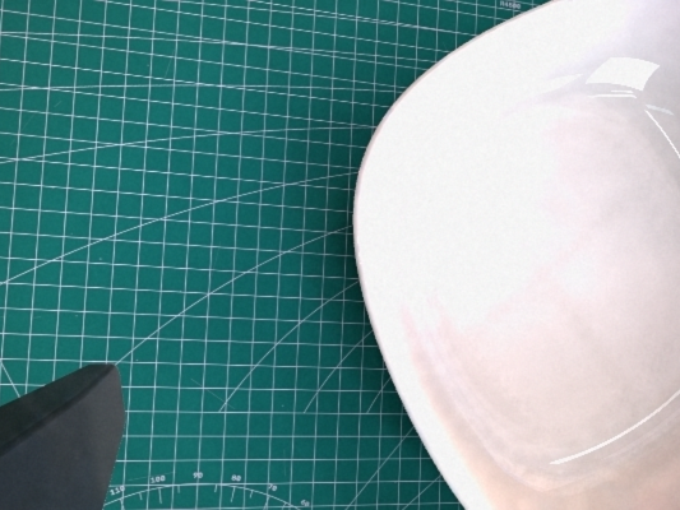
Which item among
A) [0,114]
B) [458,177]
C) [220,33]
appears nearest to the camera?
[0,114]

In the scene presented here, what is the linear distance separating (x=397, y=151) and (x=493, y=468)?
0.484ft

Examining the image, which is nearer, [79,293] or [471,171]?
[79,293]

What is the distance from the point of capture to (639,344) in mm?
368

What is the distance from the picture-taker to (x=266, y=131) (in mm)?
325

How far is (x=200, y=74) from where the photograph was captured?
0.318 metres

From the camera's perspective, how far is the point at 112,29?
0.309 metres

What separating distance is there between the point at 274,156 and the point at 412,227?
7.0cm

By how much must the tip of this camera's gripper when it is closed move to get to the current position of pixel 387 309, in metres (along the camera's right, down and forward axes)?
(0.009, 0.003, 0.206)

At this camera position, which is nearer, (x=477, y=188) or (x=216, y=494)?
(x=216, y=494)

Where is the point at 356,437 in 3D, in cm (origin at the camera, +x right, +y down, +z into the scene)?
(0.7, 8.1, 33.0)

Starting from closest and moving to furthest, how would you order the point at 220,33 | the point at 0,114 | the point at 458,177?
1. the point at 0,114
2. the point at 220,33
3. the point at 458,177

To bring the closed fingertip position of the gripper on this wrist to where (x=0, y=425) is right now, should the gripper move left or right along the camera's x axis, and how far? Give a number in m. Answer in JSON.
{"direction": "left", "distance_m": 0.049}

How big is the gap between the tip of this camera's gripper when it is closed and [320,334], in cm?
21.8

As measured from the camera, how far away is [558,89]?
1.171ft

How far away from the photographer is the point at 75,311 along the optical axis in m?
0.298

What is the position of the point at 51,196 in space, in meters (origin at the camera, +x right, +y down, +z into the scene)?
(-0.117, -0.024, 0.298)

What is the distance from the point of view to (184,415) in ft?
1.012

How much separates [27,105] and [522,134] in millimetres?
221

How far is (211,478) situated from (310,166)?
0.141 m

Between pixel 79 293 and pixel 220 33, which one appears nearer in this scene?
pixel 79 293

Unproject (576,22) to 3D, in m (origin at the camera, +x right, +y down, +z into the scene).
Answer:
(0.101, -0.100, 0.321)

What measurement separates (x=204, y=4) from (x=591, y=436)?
0.267 meters

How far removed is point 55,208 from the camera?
11.74 inches

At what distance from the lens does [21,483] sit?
79 mm

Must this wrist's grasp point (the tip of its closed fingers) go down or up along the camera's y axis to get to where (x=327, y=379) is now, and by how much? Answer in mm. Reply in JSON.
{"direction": "down", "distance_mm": 35}

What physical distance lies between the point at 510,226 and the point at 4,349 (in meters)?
0.228
